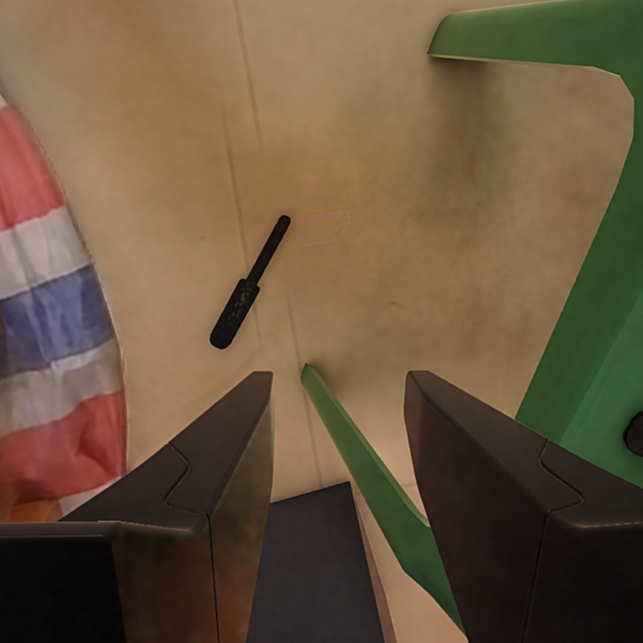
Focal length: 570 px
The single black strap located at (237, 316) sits 47 centimeters from the camera.
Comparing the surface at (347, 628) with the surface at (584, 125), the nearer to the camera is the surface at (347, 628).
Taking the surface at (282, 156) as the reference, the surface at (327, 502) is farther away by 8 centimeters.
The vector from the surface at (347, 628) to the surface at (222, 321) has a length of 24 centimeters.
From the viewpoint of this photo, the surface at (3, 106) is 40 centimeters away.
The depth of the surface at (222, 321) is 47 centimeters.
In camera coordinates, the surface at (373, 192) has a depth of 45 centimeters.
